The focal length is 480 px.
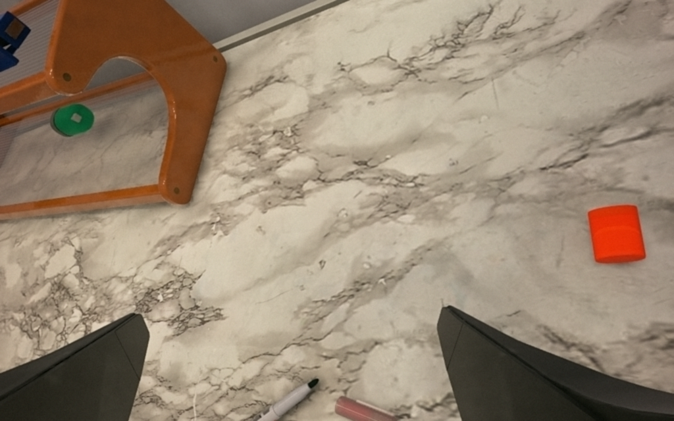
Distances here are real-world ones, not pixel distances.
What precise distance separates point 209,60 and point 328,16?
142 millimetres

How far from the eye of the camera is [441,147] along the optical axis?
0.38m

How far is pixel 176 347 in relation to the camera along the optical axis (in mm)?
434

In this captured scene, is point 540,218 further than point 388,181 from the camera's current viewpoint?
No

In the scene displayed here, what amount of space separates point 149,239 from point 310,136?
0.696 feet

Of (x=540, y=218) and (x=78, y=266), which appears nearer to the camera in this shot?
(x=540, y=218)

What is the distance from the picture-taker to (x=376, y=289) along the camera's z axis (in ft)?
1.17

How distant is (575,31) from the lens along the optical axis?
14.04 inches

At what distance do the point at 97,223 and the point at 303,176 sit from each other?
29.6 centimetres

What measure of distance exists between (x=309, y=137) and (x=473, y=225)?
18.6 cm

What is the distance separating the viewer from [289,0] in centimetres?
54.0

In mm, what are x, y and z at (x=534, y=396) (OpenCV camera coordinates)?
(36, 34, 88)

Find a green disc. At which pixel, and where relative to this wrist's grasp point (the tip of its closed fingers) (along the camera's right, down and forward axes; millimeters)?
[76, 123], offset (-315, -137, 460)

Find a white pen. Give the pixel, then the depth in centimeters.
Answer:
[276, 411], 34.6 centimeters

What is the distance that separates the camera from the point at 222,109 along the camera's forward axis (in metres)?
0.54

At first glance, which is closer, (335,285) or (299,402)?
(299,402)

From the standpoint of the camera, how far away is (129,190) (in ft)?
1.69

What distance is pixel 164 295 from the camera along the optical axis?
469mm

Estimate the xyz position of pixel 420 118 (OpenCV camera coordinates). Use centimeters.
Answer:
(6.9, -7.6, 39.7)
